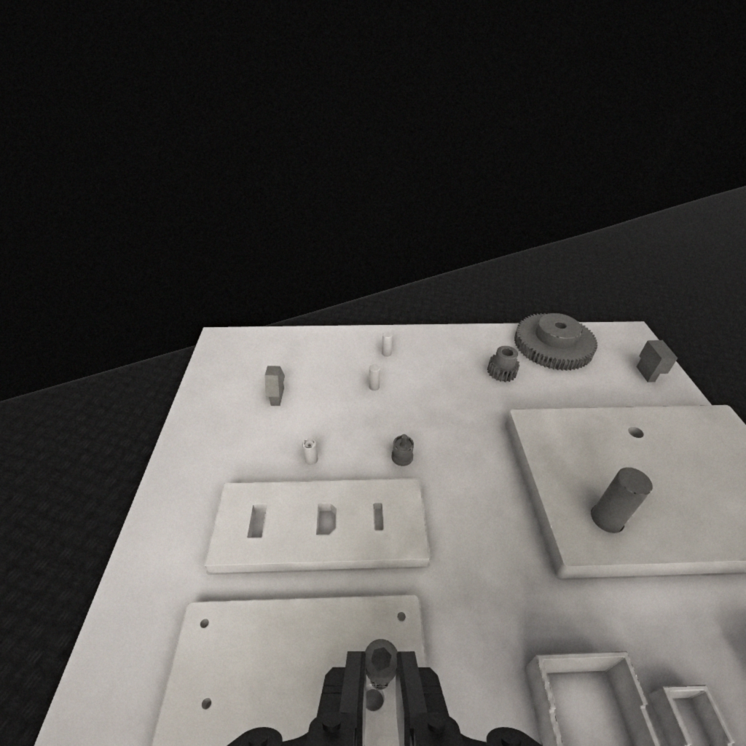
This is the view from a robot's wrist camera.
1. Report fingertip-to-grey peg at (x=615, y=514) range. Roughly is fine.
about 14cm
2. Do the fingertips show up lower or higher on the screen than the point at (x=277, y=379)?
lower
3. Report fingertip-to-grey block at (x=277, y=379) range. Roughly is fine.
about 19cm
